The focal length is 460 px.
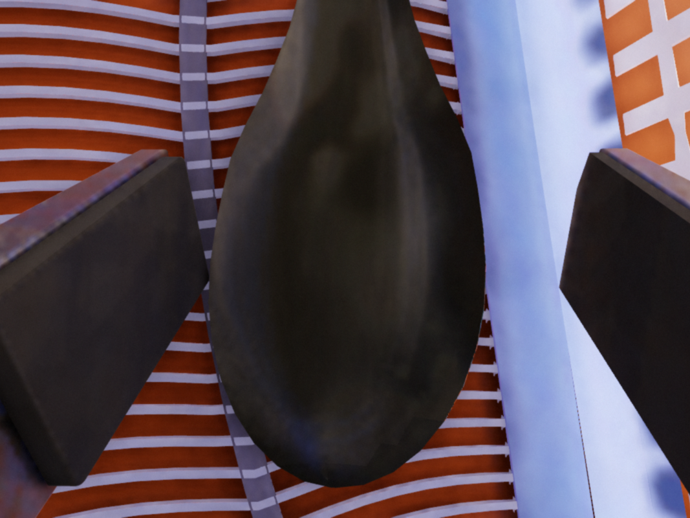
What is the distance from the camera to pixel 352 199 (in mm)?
93

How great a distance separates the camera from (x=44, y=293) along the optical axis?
0.043 metres

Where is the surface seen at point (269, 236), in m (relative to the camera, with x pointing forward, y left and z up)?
(0.089, 0.014, 0.004)

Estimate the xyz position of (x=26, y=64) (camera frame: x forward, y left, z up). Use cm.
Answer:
(9.0, 6.0, 3.7)

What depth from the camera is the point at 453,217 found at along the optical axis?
0.081 meters

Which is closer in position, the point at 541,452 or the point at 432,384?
the point at 432,384

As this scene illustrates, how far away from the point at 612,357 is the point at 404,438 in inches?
1.32

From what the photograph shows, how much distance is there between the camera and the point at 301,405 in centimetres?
8.2

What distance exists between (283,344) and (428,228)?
3.4 cm

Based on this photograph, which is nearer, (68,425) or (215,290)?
(68,425)

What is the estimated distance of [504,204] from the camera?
0.101 meters

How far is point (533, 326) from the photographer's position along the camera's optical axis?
99 mm

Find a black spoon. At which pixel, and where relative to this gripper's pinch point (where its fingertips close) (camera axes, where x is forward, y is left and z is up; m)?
[390, 287], offset (0.011, -0.003, -0.012)

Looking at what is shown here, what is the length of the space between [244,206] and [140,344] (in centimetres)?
3.5

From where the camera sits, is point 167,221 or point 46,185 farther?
point 46,185

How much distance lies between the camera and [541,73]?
0.346 ft

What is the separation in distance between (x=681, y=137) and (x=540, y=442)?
70mm

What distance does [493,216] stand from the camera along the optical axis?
101 millimetres
